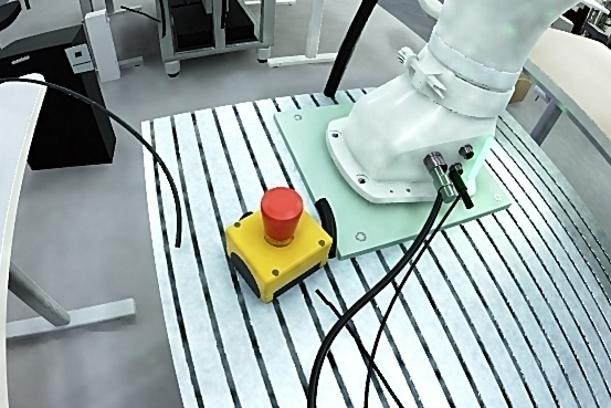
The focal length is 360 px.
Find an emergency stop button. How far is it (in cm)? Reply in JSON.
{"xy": [275, 261], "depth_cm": 30.4}
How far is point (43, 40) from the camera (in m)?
0.98
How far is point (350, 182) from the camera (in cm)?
40.8
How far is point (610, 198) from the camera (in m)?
1.57
